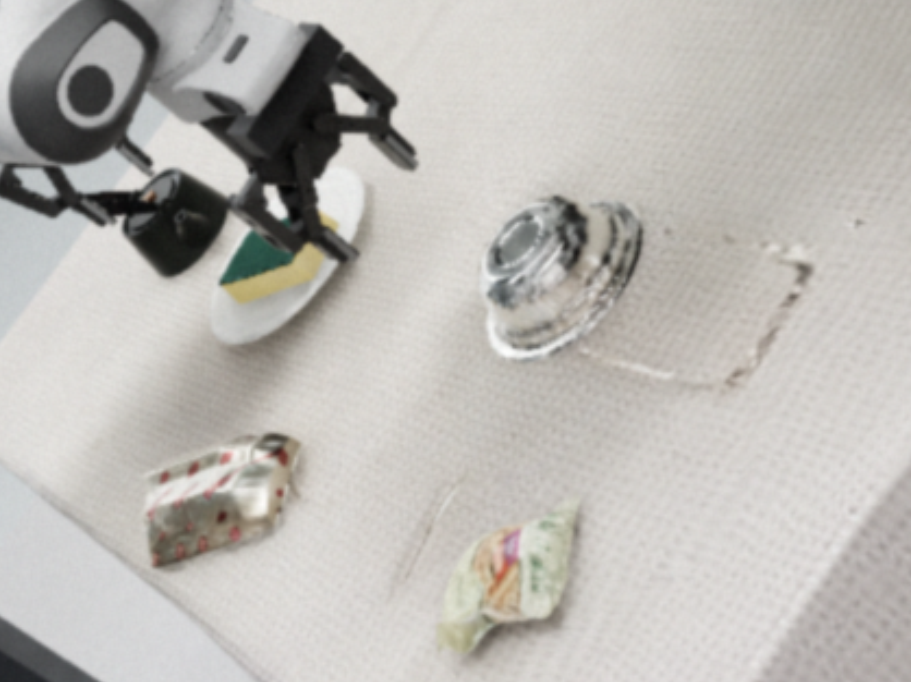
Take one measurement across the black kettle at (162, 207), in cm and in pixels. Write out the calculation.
Actual size ≈ 8.2 cm
Endpoints: (128, 239), (196, 178)
Size in pixels = √((196 - 128)² + (239 - 178)²) = 91 px
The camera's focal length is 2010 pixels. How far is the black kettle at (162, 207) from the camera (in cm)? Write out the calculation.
Distance from the camera = focal length × actual size / size in pixels = 2010 × 8.2 / 91 = 181.1 cm
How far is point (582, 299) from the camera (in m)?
1.302
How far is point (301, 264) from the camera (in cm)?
160.6
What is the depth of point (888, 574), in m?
1.037
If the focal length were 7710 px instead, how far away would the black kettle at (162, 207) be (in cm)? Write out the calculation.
Distance from the camera = focal length × actual size / size in pixels = 7710 × 8.2 / 91 = 694.7 cm
